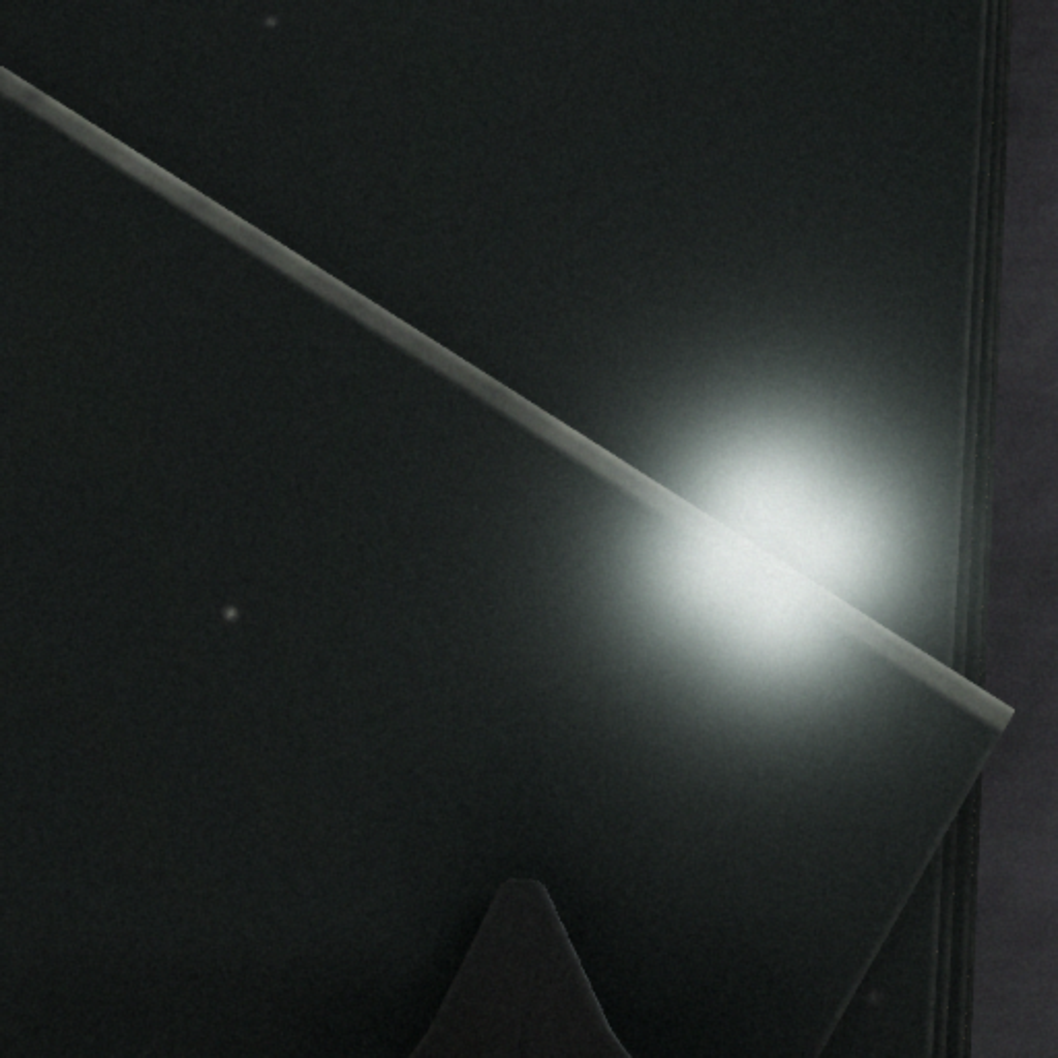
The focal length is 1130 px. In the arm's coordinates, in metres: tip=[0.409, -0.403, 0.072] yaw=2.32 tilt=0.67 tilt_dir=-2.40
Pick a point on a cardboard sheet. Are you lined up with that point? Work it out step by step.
Cardboard sheet: at (972, 658)
Where the gripper would land if it went straight down: (522, 909)
Error right in the picture ≈ 0.060 m
Error up in the picture ≈ 0.031 m
Picture right, in the arm's axes = (cos(yaw), sin(yaw)) = (cos(2.32), sin(2.32)) = (-0.681, 0.732)
Picture up, in the arm's axes = (-sin(yaw), cos(yaw)) = (-0.732, -0.681)
Move = error right × picture right + error up × picture up = 0.060 × (-0.681, 0.732) + 0.031 × (-0.732, -0.681) = (-0.064, 0.023) m
Target = tip + move = (0.409, -0.403) + (-0.064, 0.023) = (0.345, -0.380) m
Distance to move = √((-0.064)² + 0.023²) = 0.068 m
Lined up (within 0.02 m)? 0.068 ≥ 0.02, so no
